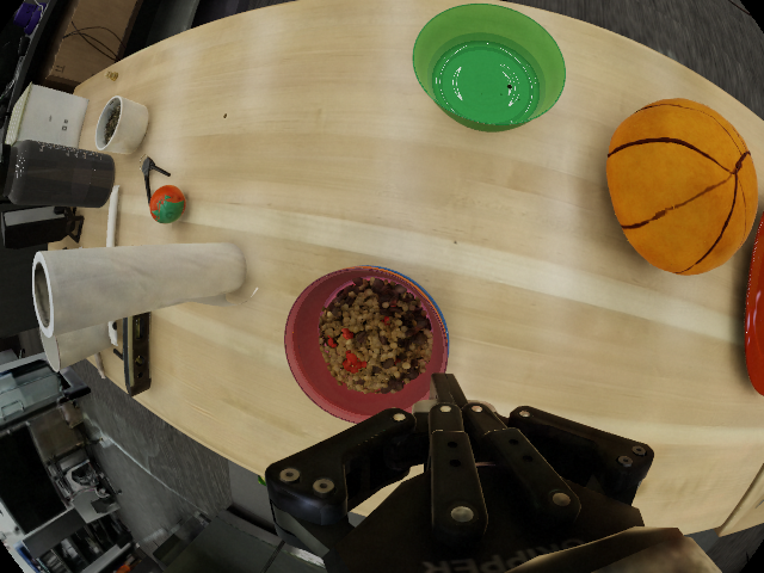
Would you need to slide right to line up with the green bowl located at <500, 59>? Yes or no?
Yes

For the fingertips to meet the white hollow cylinder, what sideways, vertical and forward/back shift is required?
20 centimeters to the left; 6 centimeters up; 4 centimeters forward

alignment move for point <297, 11>?
13 centimeters to the left; 35 centimeters up

Looking through the wrist camera, do I go up or down to face the green bowl located at <500, 59> head-on?
Up

Test item: indicate whether point <657, 337> is located left or right of the gripper.
Right

How far must I translate sideways so my jaws align with point <691, 444>?
34 centimeters to the right

Tell me how much farther the gripper must advance to line up with the green bowl located at <500, 59>.
10 centimeters

